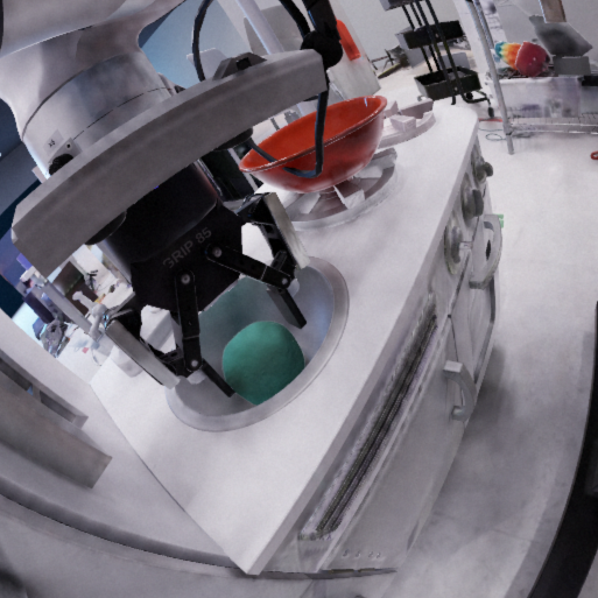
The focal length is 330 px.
**Please report the distance between the lens and the oven door at pixel [484, 307]. (Unit: inches) Roughly is fine. Tell me briefly.**
18 inches.

**Estimate the distance from the camera to pixel [282, 469]. (Unit: inches) Roughly is fine. Tell me briefly.**
About 6 inches from the camera.

**Could you estimate how far pixel [253, 213] is from the camera, in inches? Roughly is fine. Tell me briefly.**
Its depth is about 8 inches.

**What's the z-distance of pixel [224, 576] from the camera, in inches? Roughly is fine. Tell me briefly.**
Estimated at 4 inches.

**Tell me the distance from the viewpoint to pixel [117, 519]. (Unit: inches) Roughly is fine. Tell me briefly.**
That's 4 inches.

**I want the one farther from the camera, pixel [95, 546] or pixel [181, 378]. Tell me briefly.**
Pixel [181, 378] is the more distant one.

**Give the depth of pixel [162, 321] relative to the camera. (Unit: inches) Roughly is fine. Tell me briefly.**
That's 11 inches.

